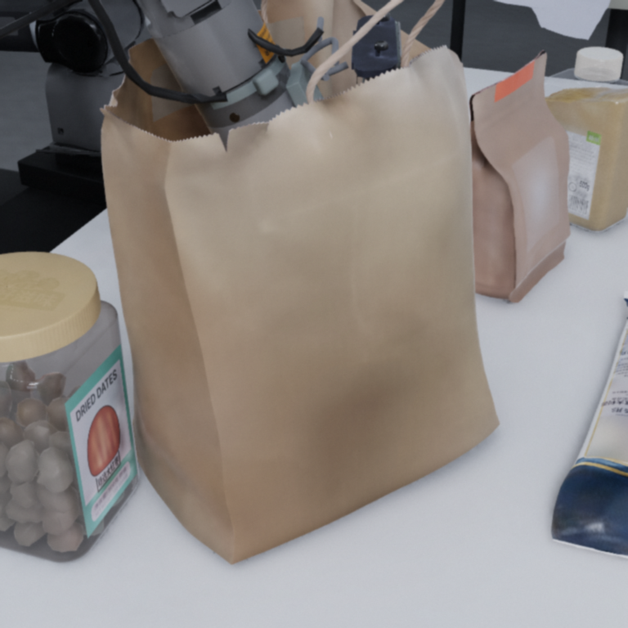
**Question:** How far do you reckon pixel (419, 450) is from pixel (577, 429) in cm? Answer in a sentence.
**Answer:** They're about 13.3 centimetres apart.

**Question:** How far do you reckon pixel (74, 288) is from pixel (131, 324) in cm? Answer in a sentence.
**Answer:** They're about 3.6 centimetres apart.

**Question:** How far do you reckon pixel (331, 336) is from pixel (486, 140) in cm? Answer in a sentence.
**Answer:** They're about 31.4 centimetres apart.

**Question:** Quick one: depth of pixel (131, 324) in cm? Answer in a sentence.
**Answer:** That's 53.8 centimetres.

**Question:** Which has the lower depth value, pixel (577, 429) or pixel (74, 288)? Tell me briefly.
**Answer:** Should be pixel (74, 288).

